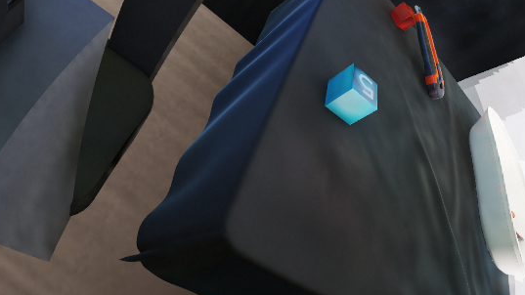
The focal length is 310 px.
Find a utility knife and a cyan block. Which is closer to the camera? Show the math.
Utility knife: at (434, 69), depth ≈ 41.9 cm
Cyan block: at (360, 92), depth ≈ 23.1 cm
Depths: 23.1 < 41.9
Closer: cyan block
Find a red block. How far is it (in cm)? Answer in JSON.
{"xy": [400, 15], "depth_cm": 46.6}
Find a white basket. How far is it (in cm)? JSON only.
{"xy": [488, 149], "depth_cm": 40.5}
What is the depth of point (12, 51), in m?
0.111
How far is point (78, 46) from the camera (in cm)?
13.8
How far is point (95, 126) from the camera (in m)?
0.595
